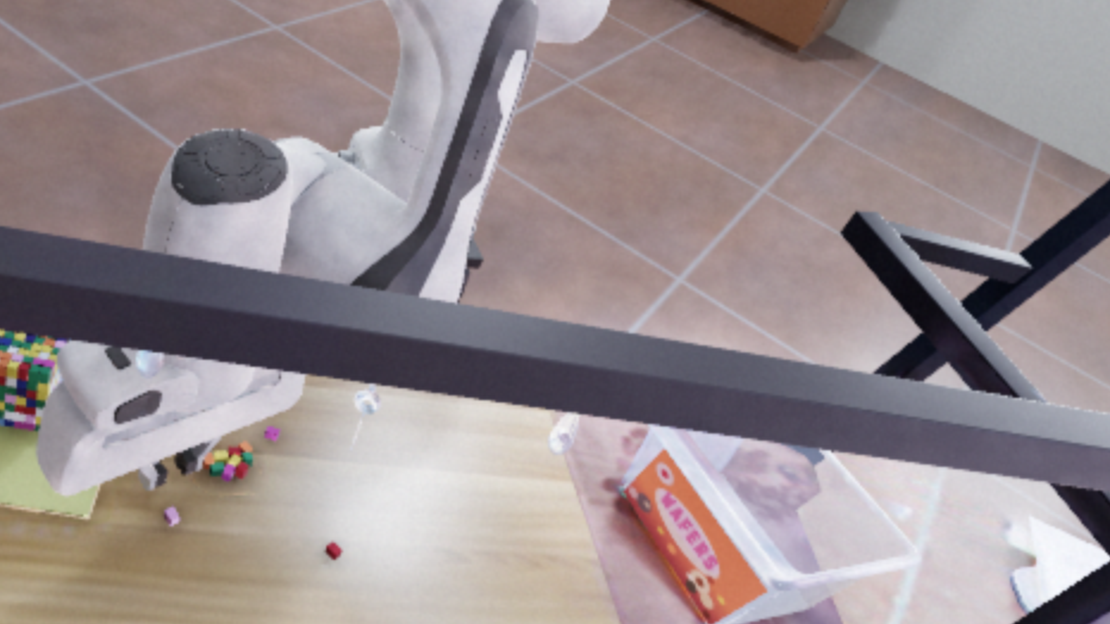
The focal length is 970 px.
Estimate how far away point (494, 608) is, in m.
0.780
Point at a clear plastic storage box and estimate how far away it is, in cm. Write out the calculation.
Position in the image: (792, 544)
Endpoints: (671, 566), (837, 459)
Apparent span = sqrt((837 - 671)^2 + (566 - 459)^2) = 197 px
Actual span ≈ 18.2 cm
Depth = focal length * actual span / apparent span = 970 * 18.2 / 197 = 89.6 cm
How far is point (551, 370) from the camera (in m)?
0.455
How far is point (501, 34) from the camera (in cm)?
59.2
